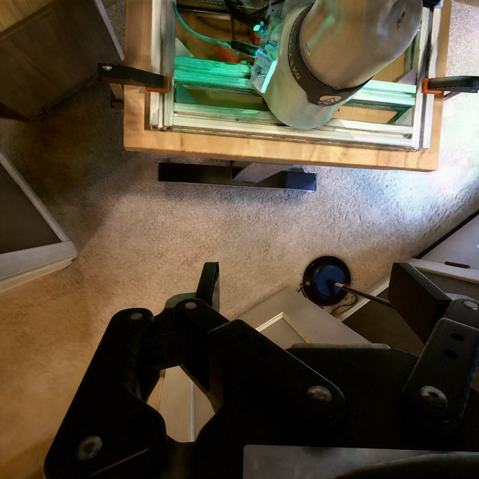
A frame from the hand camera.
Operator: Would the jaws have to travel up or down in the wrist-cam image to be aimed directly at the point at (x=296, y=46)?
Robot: Up.
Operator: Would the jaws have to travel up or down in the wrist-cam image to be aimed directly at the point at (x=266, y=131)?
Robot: Up.
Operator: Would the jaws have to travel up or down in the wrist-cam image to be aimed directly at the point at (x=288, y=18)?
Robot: Up.
